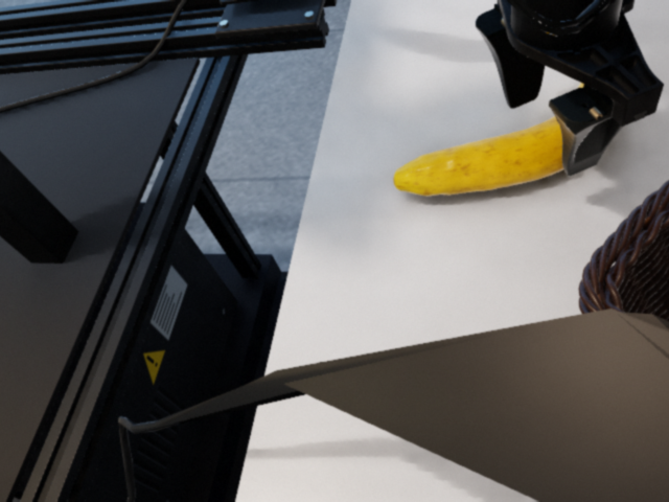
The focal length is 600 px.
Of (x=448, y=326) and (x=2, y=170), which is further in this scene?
(x=2, y=170)

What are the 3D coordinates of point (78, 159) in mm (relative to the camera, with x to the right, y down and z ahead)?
(-260, -93, 608)

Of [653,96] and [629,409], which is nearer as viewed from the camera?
[629,409]

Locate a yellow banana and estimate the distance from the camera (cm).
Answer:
(476, 162), 40.9 cm

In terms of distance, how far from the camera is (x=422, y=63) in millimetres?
528

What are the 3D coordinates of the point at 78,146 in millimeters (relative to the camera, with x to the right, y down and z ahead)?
(-265, -108, 620)

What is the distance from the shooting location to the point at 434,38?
0.544 meters

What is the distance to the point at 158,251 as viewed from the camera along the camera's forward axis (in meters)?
0.527

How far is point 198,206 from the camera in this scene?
35.51 inches

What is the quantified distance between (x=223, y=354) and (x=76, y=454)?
0.563 meters

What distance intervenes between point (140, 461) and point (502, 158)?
0.612 m

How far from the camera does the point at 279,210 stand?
4.857ft

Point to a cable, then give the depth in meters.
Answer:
(106, 78), 0.669 meters

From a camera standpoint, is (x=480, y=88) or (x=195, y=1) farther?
(x=195, y=1)

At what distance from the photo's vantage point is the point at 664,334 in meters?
0.197

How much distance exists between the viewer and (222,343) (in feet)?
3.230

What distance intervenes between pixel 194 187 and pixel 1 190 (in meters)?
0.173

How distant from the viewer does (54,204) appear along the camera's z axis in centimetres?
57.7

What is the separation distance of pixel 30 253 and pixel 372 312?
1.049 feet
